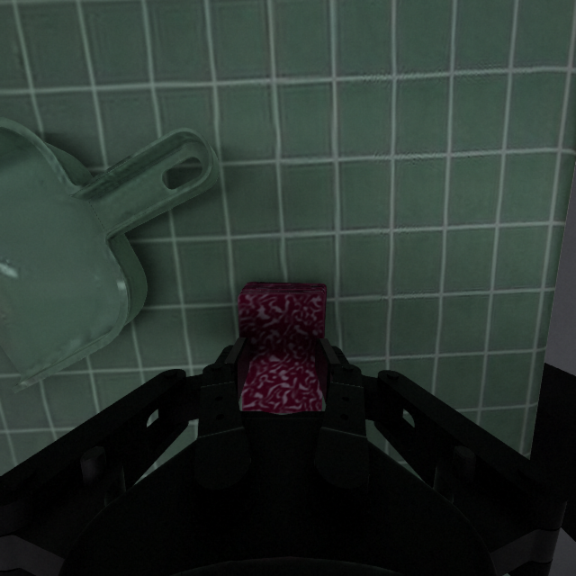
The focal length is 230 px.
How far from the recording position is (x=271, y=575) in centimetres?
2.1

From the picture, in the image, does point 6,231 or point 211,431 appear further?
point 6,231

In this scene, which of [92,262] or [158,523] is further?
[92,262]

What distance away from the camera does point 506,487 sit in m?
0.057

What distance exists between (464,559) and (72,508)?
0.279 feet

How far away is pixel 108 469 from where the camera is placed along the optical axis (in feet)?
0.215

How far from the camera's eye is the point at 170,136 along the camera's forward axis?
11.5 cm

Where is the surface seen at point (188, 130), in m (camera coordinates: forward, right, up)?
(0.113, -0.048, 0.077)

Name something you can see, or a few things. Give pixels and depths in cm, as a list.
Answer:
- light green dustpan (62, 254): 16.0 cm

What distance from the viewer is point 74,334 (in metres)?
0.169

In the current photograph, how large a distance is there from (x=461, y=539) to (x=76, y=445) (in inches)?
3.73

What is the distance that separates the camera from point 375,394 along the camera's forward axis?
10.0cm

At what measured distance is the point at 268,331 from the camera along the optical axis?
0.156 metres

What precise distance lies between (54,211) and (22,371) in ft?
0.402

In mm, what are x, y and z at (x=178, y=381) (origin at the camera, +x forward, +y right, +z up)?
(96, -45, -38)

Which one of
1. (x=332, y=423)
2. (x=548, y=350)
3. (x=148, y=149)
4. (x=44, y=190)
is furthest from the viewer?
(x=548, y=350)

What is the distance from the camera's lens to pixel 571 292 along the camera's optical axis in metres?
0.906

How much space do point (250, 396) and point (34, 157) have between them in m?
0.211
